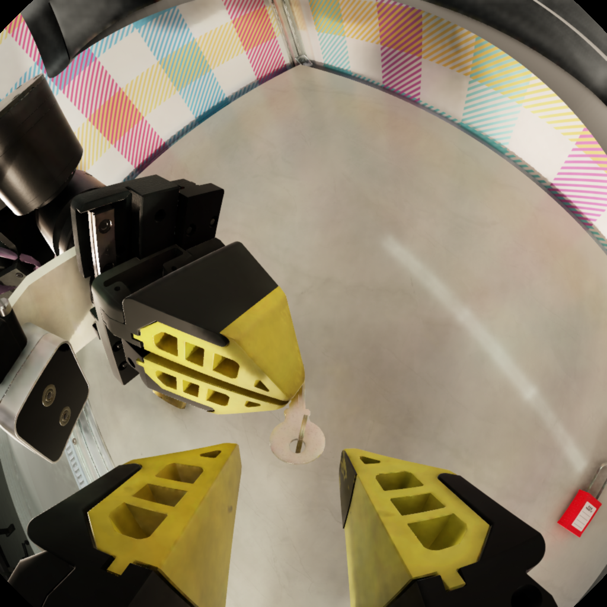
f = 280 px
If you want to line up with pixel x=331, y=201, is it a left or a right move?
right

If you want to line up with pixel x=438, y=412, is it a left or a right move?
right

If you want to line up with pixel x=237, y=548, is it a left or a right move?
left

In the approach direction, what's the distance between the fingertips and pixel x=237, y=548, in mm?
78 mm

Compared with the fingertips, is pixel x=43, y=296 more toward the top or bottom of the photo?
top

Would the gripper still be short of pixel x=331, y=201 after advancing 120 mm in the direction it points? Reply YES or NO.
YES

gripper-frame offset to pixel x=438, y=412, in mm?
right by 133 mm, then down by 83 mm, then forward by 124 mm

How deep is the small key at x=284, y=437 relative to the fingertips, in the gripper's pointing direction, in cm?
0.8 cm

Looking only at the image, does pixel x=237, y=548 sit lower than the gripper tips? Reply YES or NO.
YES

